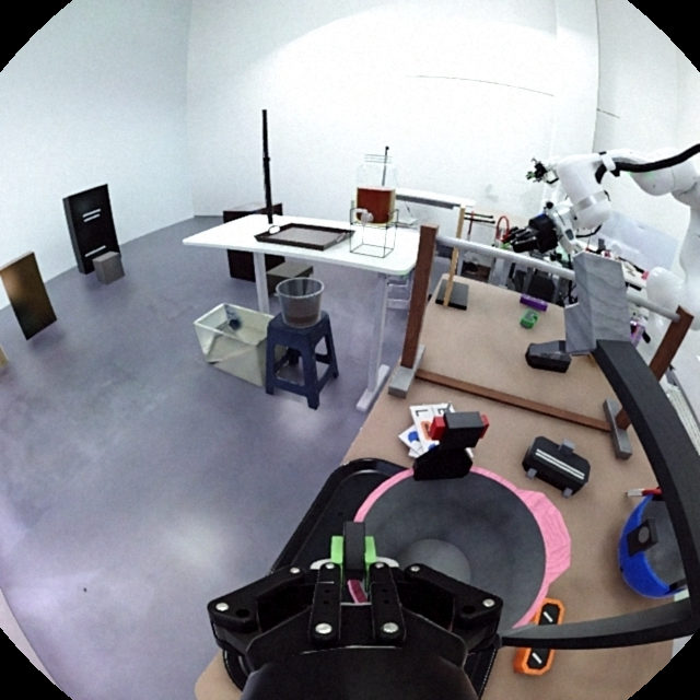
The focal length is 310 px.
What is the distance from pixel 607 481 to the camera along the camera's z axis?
355 mm

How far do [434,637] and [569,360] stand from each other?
68.3 cm

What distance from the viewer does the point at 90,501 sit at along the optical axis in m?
1.013

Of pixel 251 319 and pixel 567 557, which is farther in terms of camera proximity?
pixel 251 319

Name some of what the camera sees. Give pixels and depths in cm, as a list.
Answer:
- rack (422, 283): 45.6 cm
- case (559, 467): 35.6 cm
- pink helmet (516, 557): 19.2 cm
- bucket (304, 314): 143.6 cm
- stool (303, 337): 146.1 cm

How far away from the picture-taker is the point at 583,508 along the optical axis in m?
0.326

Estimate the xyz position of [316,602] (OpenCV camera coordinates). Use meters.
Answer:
(-0.014, 0.107, 0.099)

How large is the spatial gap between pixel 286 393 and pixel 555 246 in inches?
60.22

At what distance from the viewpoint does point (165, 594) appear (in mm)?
775

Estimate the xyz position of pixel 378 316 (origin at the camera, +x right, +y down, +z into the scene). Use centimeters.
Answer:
(13.9, -16.0, 146.2)

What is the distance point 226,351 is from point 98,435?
983 millimetres

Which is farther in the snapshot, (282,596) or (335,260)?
(335,260)

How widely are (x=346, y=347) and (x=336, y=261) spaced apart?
1.146m

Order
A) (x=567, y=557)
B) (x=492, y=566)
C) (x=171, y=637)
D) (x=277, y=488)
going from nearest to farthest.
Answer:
(x=567, y=557) < (x=492, y=566) < (x=171, y=637) < (x=277, y=488)

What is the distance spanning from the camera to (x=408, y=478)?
231 mm

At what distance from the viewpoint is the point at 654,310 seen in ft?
1.000

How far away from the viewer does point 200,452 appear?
1374 millimetres

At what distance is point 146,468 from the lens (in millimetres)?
1241
